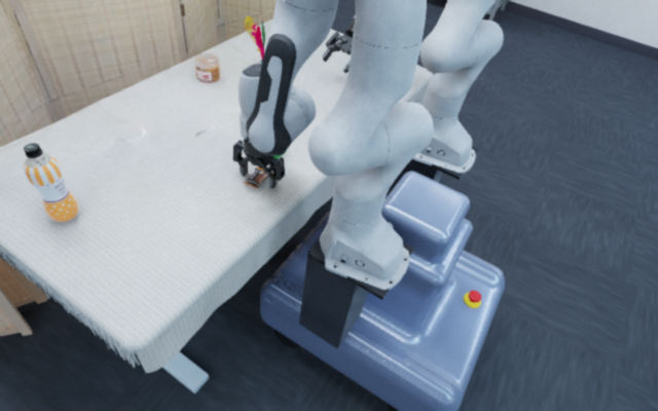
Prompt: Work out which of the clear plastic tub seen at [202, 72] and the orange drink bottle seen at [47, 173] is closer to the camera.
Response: orange drink bottle

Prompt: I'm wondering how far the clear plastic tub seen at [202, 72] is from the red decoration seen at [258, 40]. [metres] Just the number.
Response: 0.22

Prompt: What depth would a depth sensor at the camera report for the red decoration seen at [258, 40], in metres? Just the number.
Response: 1.47

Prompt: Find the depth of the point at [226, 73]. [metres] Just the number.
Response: 1.52

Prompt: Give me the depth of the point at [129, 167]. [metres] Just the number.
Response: 1.15

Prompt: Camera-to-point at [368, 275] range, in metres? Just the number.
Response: 0.99

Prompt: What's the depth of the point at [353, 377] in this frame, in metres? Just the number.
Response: 1.41

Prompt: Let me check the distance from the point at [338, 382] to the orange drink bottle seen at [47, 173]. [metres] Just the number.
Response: 1.14

